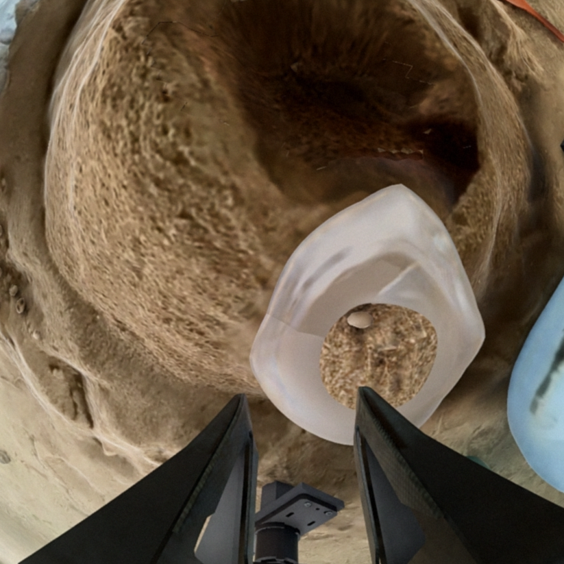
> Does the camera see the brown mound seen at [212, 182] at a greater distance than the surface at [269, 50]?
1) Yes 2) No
2
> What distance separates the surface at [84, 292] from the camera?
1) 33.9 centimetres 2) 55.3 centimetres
1
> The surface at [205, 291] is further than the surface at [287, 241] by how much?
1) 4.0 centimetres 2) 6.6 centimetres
1
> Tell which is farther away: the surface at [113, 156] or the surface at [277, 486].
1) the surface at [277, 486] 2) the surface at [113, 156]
1
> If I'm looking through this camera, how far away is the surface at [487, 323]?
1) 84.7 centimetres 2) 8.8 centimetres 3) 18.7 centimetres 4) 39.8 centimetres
4
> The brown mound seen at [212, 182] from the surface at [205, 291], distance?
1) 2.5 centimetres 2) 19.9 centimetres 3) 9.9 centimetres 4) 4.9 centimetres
3
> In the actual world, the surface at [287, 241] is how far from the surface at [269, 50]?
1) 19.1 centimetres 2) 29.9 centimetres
1
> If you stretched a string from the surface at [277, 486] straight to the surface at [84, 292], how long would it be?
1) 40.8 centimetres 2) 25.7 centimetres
1
